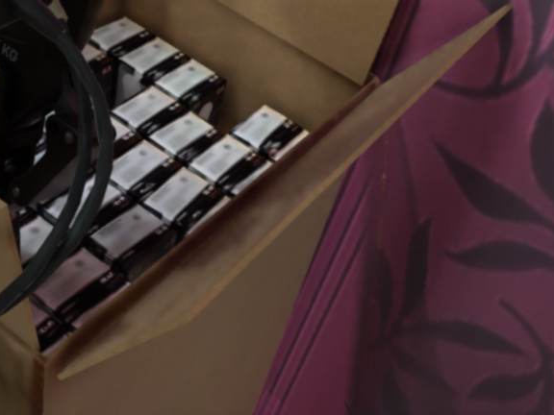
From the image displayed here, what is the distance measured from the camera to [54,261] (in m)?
0.30

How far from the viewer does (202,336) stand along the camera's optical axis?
1.946ft

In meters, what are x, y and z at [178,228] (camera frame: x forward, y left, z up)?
(0.570, 0.068, -0.014)

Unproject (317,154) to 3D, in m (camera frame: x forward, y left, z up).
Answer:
(0.499, -0.025, 0.032)

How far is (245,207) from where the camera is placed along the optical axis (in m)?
0.50

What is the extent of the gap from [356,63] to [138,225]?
20.1cm

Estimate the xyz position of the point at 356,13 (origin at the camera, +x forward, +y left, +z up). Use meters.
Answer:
(0.598, -0.057, 0.139)

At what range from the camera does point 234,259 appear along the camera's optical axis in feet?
1.13

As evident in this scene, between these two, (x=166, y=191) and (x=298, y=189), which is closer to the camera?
(x=298, y=189)

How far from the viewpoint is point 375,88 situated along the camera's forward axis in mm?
617

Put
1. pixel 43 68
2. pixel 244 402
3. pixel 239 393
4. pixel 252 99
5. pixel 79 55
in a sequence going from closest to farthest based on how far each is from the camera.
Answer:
pixel 79 55
pixel 43 68
pixel 252 99
pixel 239 393
pixel 244 402

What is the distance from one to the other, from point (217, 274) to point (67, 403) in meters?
0.15

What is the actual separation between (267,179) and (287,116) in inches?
7.12

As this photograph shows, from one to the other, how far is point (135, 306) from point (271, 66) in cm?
29.9

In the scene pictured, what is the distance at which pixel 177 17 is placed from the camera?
0.70m

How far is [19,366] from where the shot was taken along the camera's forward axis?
15.94 inches

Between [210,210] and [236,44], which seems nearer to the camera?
[210,210]

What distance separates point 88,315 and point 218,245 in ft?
0.41

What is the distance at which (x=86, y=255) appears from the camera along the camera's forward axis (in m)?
0.54

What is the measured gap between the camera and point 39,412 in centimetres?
42.2

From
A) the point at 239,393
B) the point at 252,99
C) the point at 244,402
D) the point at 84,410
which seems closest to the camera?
the point at 84,410

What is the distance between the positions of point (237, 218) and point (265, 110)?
21.5cm

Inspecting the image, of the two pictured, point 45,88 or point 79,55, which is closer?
point 79,55
